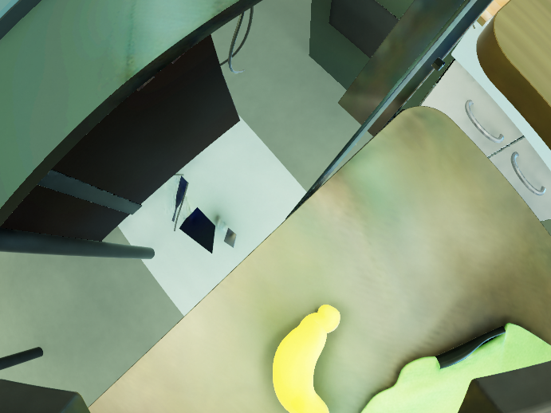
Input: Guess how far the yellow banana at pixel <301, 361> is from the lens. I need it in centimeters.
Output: 17.7 cm
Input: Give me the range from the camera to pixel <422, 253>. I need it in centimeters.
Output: 20.3 cm
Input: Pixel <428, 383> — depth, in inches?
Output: 7.4 in
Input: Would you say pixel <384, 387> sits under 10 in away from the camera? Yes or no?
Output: yes
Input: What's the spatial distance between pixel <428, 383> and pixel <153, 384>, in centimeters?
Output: 16.6 cm
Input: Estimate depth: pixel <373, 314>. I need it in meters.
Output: 0.200 m
